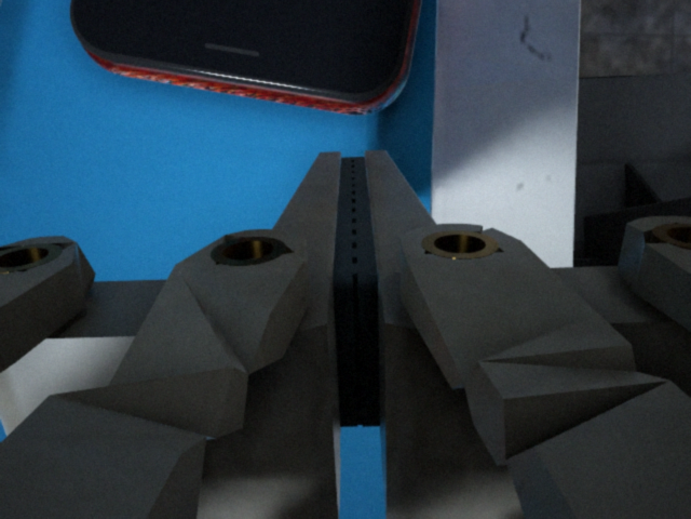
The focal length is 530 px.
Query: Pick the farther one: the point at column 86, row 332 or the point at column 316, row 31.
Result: the point at column 316, row 31
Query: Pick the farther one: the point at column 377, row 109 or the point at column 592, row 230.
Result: the point at column 592, row 230
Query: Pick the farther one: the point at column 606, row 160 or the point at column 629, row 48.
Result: the point at column 629, row 48
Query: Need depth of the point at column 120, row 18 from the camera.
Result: ~114 millimeters
